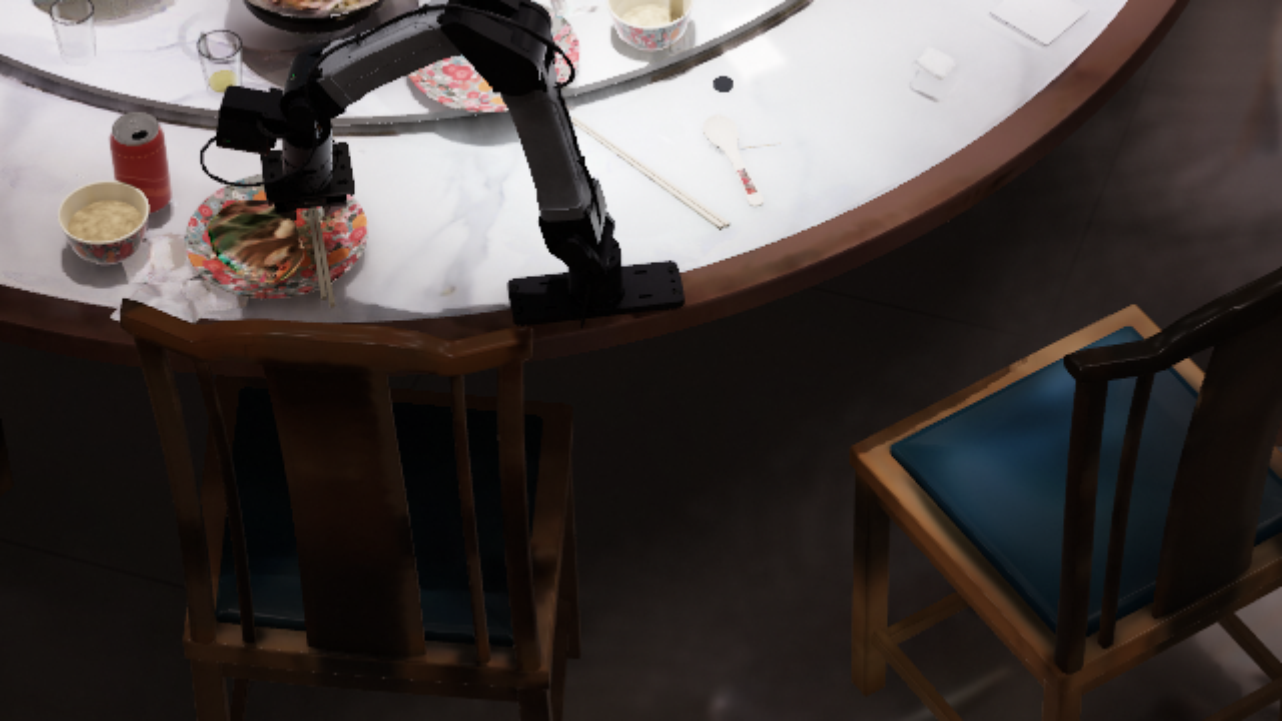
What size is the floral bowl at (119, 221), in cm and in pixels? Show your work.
Actual span ≈ 10.8 cm
Edges: (58, 222), (147, 222)
Apparent span = 147 - 58 = 89 px
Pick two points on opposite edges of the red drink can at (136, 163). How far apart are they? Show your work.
Actual span ≈ 6.5 cm
Edges: (112, 167), (167, 159)
Apparent span = √((167 - 112)² + (167 - 159)²) = 56 px
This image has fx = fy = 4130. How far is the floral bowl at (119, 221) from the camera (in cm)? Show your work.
Distance = focal length · actual span / apparent span = 4130 · 10.8 / 89 = 501.2 cm
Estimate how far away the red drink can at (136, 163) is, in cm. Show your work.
Distance = focal length · actual span / apparent span = 4130 · 6.5 / 56 = 479.4 cm
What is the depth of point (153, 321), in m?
4.40
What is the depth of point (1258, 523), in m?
4.88
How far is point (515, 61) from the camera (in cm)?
446.5
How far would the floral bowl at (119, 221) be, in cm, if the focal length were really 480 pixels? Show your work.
Distance = focal length · actual span / apparent span = 480 · 10.8 / 89 = 58.2 cm
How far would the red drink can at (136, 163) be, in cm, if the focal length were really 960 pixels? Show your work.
Distance = focal length · actual span / apparent span = 960 · 6.5 / 56 = 111.4 cm
